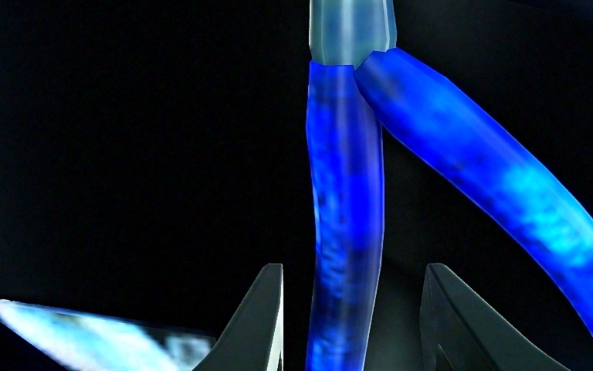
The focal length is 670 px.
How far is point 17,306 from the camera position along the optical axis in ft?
0.513

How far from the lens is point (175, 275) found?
0.484 feet

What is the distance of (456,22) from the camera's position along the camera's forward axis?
11.0cm

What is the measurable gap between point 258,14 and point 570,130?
0.058 m

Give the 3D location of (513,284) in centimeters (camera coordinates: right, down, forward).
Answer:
(4.5, 2.1, 14.0)

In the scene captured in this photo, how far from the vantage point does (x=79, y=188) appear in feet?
0.455

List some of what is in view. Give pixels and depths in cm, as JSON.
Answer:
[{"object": "blue handled pliers", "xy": [343, 87], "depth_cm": 10.7}]

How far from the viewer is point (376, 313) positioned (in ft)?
0.476

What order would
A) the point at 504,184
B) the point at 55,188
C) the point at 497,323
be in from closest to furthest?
1. the point at 497,323
2. the point at 504,184
3. the point at 55,188

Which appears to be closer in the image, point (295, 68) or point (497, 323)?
point (497, 323)

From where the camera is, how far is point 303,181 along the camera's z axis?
129 mm

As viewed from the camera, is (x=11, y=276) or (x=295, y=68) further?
(x=11, y=276)

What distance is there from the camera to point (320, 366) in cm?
14.4

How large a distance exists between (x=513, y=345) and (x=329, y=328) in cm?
5.5

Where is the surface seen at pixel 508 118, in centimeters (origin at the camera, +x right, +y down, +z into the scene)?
(3.7, -1.2, 11.8)

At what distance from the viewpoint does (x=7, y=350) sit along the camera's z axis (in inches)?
6.58

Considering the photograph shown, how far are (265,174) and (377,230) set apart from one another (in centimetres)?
2.4

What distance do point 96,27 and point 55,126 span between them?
0.93 inches
